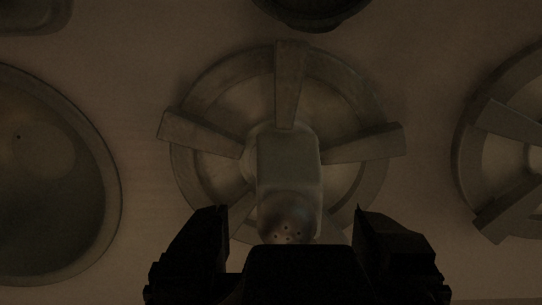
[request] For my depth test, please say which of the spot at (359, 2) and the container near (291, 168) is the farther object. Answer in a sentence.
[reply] Out of the spot at (359, 2) and the container near (291, 168), the one further from the camera is the container near (291, 168).
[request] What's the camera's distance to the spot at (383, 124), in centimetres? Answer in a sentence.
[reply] Along the camera's viewing axis, the spot at (383, 124) is 23.0 cm out.
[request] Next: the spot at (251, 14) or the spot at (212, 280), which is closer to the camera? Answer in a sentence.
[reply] Between the spot at (251, 14) and the spot at (212, 280), the one more in the foreground is the spot at (212, 280).
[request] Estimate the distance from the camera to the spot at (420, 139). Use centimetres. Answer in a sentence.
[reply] From the viewpoint of this photo, the spot at (420, 139) is 24.4 cm away.
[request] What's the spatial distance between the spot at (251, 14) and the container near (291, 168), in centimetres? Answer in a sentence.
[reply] As the crow flies, the spot at (251, 14) to the container near (291, 168) is 8.7 cm.
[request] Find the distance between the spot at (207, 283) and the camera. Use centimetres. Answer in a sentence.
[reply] The camera sees the spot at (207, 283) at a depth of 12.8 cm.
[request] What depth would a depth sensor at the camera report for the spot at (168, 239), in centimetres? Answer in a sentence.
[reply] The spot at (168, 239) appears at a camera distance of 27.3 cm.
